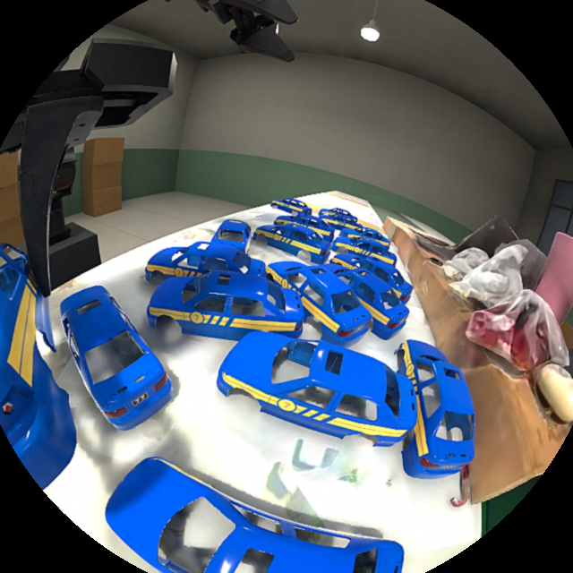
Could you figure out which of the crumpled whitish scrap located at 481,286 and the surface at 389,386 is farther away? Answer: The crumpled whitish scrap located at 481,286.
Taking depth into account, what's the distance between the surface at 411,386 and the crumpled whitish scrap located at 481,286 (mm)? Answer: 166 mm.
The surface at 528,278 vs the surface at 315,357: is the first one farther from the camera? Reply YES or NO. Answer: YES.
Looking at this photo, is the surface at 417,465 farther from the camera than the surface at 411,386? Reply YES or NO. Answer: NO.
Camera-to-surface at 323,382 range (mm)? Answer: 103 mm.
